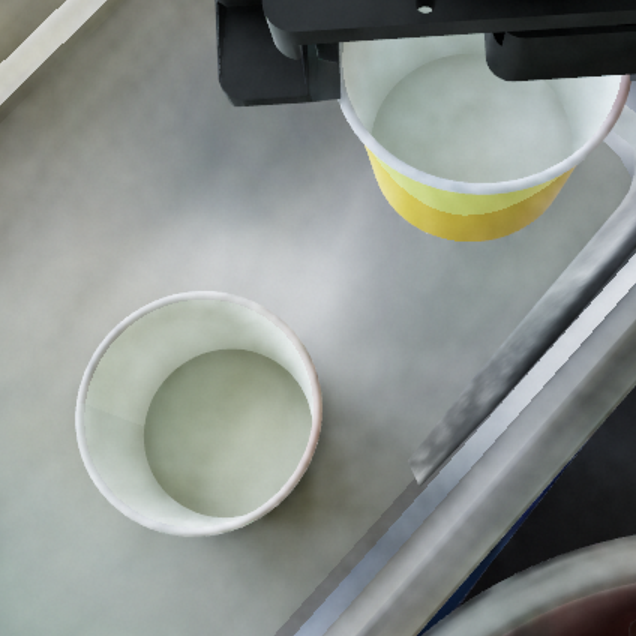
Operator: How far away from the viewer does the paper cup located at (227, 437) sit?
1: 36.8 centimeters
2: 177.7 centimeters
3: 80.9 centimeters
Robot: 1
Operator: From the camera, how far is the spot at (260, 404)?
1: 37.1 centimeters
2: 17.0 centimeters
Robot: 1
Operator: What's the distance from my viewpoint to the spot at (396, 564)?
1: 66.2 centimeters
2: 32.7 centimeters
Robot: 2
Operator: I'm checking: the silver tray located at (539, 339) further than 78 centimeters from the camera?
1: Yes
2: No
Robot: 2
